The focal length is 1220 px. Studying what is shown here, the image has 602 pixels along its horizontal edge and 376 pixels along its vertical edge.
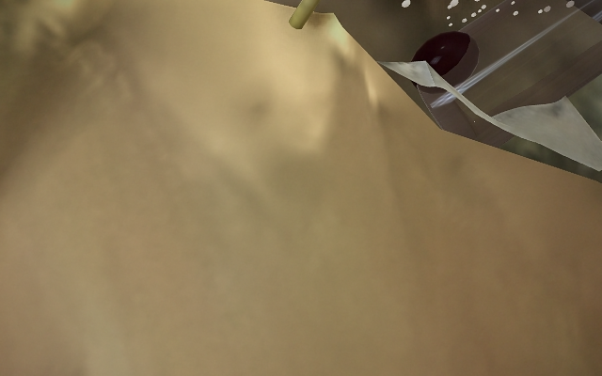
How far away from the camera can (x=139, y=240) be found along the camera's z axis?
10.96 inches

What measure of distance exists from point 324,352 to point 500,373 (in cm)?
4.2

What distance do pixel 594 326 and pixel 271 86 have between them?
9.7 cm

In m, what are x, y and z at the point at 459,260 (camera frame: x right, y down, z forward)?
(0.037, 0.017, 0.282)

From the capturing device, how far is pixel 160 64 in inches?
10.78

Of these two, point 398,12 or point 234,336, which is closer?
point 234,336

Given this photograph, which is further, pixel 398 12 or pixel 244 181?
pixel 398 12

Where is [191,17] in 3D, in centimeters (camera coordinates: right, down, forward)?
(-2.5, -3.8, 27.3)

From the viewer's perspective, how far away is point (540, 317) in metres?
0.289

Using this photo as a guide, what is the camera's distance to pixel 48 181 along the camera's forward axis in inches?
10.91

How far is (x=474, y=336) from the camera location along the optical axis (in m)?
0.284

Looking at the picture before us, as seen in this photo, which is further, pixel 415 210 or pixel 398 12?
pixel 398 12

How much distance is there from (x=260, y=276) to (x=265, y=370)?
2.2 centimetres

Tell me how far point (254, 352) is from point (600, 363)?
8.4 centimetres

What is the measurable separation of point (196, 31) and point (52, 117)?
3.8cm

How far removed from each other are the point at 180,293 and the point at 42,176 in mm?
41

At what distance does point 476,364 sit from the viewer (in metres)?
0.284

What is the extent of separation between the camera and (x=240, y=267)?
10.98 inches

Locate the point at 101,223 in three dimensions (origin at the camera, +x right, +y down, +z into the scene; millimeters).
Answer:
(-46, 8, 278)

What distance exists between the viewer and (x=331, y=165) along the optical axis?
0.276 metres

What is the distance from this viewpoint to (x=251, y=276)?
279 millimetres
